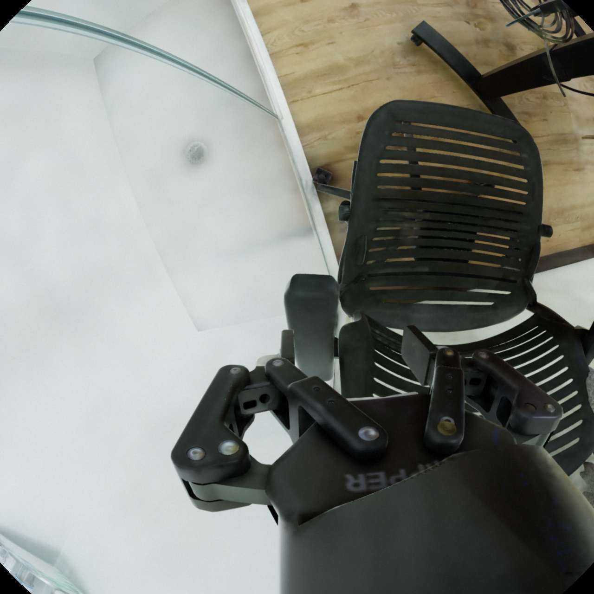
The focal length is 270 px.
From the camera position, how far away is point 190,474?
0.06 meters

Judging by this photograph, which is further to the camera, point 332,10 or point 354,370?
point 332,10

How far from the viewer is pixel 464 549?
0.02m

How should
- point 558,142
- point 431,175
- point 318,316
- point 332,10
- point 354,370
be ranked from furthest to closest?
point 558,142 > point 332,10 > point 431,175 > point 354,370 > point 318,316

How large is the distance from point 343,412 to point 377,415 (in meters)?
0.01

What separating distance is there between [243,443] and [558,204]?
1.40 metres

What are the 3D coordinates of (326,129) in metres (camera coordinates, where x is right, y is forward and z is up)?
(0.103, 0.819, 0.576)

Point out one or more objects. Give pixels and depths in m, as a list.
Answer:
- black chair (435, 247): 0.562 m

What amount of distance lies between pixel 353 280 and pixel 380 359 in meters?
0.20

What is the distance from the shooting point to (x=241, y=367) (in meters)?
0.11

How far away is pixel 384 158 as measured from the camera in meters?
0.43

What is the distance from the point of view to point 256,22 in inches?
24.94

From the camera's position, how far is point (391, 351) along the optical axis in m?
0.41

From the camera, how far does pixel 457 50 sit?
1.735 ft

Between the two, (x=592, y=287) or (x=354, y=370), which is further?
(x=592, y=287)

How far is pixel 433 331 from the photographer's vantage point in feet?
1.93

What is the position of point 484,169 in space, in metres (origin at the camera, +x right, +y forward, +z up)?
(0.371, 0.414, 0.252)

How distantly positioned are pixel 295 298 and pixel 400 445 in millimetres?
166
